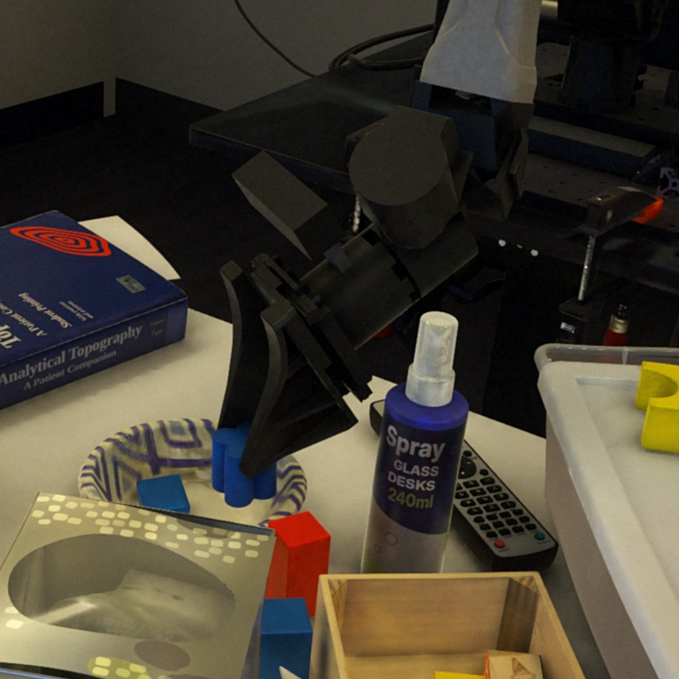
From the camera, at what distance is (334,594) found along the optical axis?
2.392 ft

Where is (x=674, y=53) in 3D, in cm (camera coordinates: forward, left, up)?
(143.3, -36.8, 31.4)

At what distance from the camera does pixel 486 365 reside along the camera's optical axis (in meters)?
2.716

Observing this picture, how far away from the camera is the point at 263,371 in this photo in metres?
0.849

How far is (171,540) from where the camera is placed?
56.0 centimetres

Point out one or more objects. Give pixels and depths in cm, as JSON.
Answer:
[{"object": "yellow block", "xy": [657, 383], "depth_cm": 83.0}, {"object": "book", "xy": [84, 308], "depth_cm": 104.1}, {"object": "spray bottle", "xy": [400, 506], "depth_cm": 78.3}]

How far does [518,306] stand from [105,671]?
0.720m

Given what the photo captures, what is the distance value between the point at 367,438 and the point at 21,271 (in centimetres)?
32.8

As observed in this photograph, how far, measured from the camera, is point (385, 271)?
0.800m

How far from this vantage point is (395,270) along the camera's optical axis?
81.2 centimetres

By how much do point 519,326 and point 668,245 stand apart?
187 millimetres

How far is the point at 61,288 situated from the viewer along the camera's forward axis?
1063 millimetres

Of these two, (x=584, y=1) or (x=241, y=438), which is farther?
(x=584, y=1)

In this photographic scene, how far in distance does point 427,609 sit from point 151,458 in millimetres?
247

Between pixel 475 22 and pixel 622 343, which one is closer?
pixel 475 22

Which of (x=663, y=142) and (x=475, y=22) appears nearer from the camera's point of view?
(x=475, y=22)

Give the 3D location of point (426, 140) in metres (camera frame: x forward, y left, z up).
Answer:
(0.752, -0.051, 0.115)

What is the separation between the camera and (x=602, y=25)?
112.5 cm
